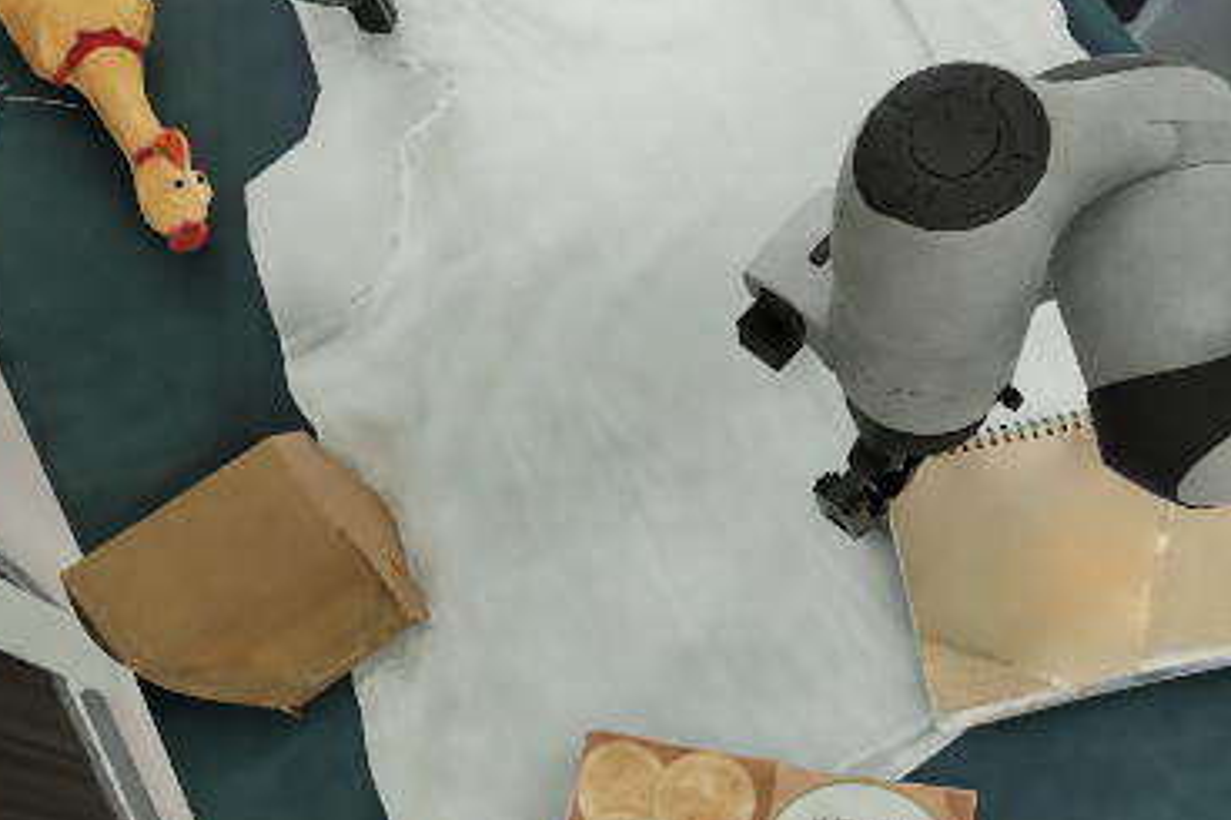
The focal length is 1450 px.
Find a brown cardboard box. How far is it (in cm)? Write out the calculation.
Location: (255, 553)
Endpoints: (185, 492), (319, 692)
Span in the image = √((319 - 185)² + (692 - 492)²) = 241 px
Physical span ≈ 12.8 cm
Distance = focal length × physical span / span in the image = 1450 × 12.8 / 241 = 77.0 cm
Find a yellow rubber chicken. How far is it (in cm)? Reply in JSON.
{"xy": [58, 31], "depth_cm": 88.8}
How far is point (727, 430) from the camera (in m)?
0.843
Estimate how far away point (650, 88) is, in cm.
93.1
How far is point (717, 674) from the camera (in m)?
0.789
